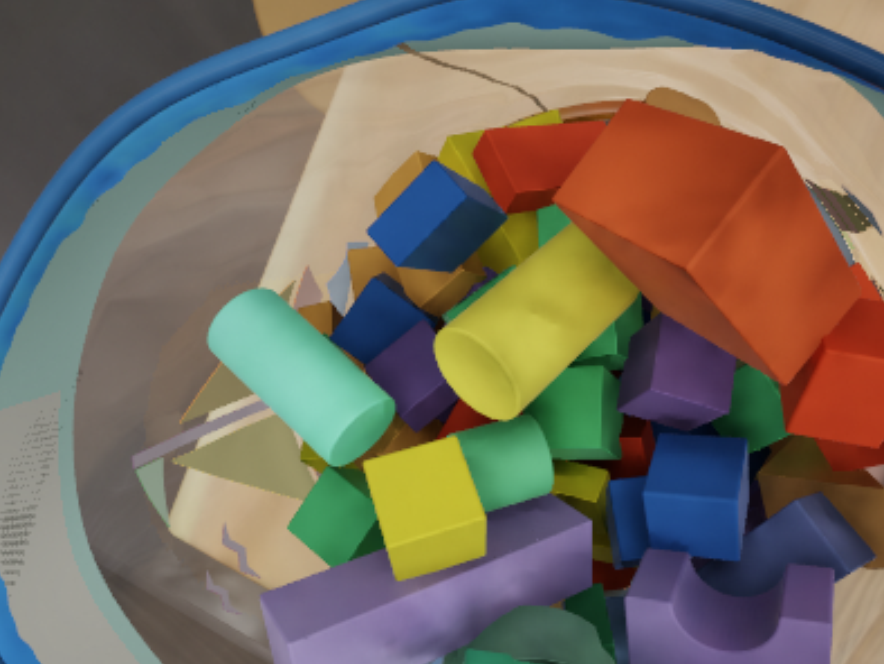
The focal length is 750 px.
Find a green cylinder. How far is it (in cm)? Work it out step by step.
Pixel: (274, 364)
Edges: (226, 305), (374, 443)
Size in pixels = sqrt((374 - 226)^2 + (443 - 305)^2) = 202 px
Physical size: about 8.0 cm
Distance = focal length * physical size / size in pixels = 750 * 8.0 / 202 = 29.7 cm
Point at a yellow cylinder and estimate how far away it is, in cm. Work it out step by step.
Pixel: (535, 308)
Edges: (494, 285), (569, 364)
Size in pixels = sqrt((569 - 494)^2 + (364 - 285)^2) = 109 px
Physical size: about 3.9 cm
Distance = focal length * physical size / size in pixels = 750 * 3.9 / 109 = 26.8 cm
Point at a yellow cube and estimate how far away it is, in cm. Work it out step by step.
Pixel: (438, 523)
Edges: (411, 446), (446, 567)
Size in pixels = sqrt((446 - 411)^2 + (567 - 446)^2) = 126 px
Physical size: about 4.8 cm
Distance = focal length * physical size / size in pixels = 750 * 4.8 / 126 = 28.6 cm
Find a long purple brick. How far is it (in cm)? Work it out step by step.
Pixel: (537, 555)
Edges: (274, 660), (589, 520)
Size in pixels = sqrt((589 - 274)^2 + (660 - 520)^2) = 345 px
Physical size: about 13.5 cm
Distance = focal length * physical size / size in pixels = 750 * 13.5 / 345 = 29.3 cm
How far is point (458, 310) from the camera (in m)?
0.31
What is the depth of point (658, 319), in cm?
30.8
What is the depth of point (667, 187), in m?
0.21
